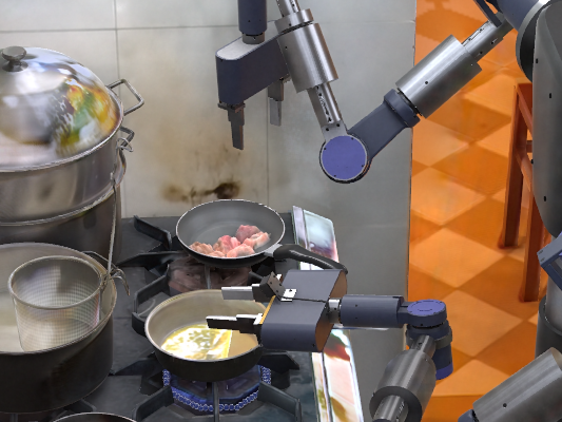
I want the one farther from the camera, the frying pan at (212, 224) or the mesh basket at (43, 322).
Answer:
frying pan
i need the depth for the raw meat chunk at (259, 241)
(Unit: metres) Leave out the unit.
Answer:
3.20
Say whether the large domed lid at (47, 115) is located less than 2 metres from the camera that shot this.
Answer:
No.
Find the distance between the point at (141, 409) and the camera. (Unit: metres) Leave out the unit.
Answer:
2.84
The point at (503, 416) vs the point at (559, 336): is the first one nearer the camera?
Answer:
Yes.
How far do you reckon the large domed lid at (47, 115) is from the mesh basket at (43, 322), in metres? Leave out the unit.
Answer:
0.34
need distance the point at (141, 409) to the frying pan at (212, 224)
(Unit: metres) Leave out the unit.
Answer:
0.50
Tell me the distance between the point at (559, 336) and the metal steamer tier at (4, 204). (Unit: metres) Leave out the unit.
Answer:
0.88
